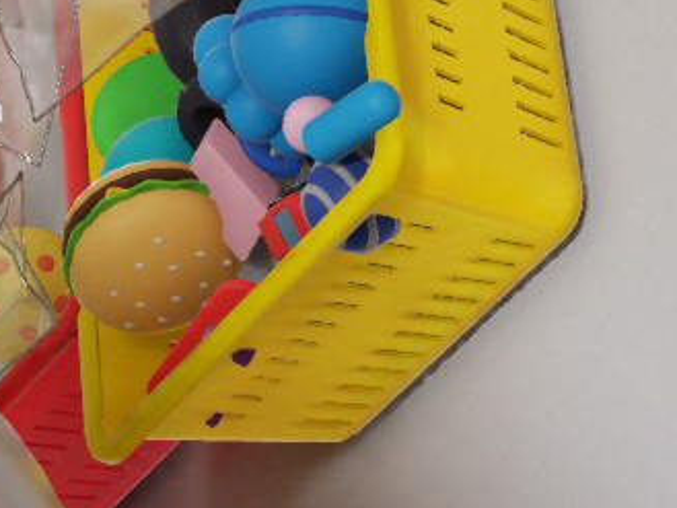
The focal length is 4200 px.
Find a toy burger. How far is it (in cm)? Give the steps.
Location: (140, 227)
Edge pixels: (107, 173), (177, 328)
Size in pixels = √((177 − 107)² + (328 − 173)²) = 170 px
Real size ≈ 3.6 cm
Depth = focal length × real size ÷ size in pixels = 4200 × 3.6 ÷ 170 = 88.9 cm
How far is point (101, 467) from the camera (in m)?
0.94
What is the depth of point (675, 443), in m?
0.77
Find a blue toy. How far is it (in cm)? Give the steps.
Location: (293, 62)
Edge pixels: (243, 84), (364, 46)
Size in pixels = √((364 − 243)² + (84 − 46)²) = 127 px
Real size ≈ 2.5 cm
Depth = focal length × real size ÷ size in pixels = 4200 × 2.5 ÷ 127 = 82.7 cm
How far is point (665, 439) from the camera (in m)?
0.78
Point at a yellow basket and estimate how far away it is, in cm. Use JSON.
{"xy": [540, 188], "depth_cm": 80.8}
